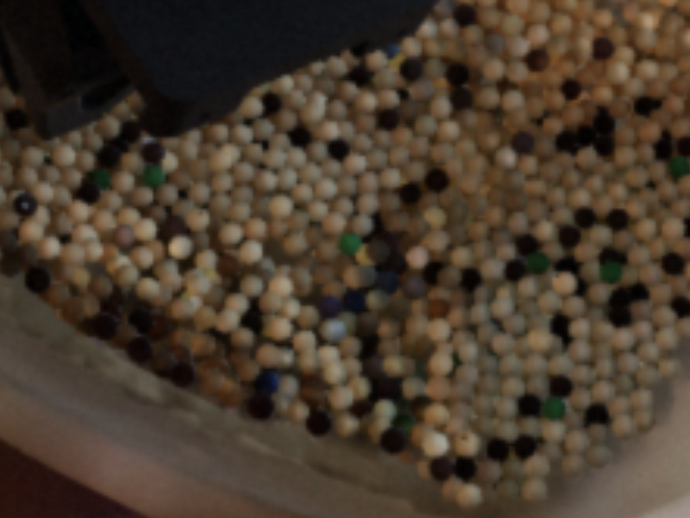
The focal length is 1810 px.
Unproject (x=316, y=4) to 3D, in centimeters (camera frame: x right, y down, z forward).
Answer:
(-0.5, -4.4, 31.6)

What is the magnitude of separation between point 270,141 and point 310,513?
0.344 ft

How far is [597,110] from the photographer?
1.448 feet

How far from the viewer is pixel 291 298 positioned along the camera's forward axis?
417mm

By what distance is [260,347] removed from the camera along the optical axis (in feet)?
1.32

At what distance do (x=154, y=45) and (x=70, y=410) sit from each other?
0.09 m

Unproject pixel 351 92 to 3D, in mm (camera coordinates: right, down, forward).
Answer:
(1, -40, 435)

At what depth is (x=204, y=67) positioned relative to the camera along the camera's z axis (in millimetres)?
302

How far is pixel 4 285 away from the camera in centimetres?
40.5

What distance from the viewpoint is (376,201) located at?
1.398ft

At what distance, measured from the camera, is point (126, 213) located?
41.5 centimetres

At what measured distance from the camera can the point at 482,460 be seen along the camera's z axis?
0.40 metres

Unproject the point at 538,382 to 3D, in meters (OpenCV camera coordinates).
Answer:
(0.043, 0.028, 0.404)

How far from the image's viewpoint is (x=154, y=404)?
0.39 m
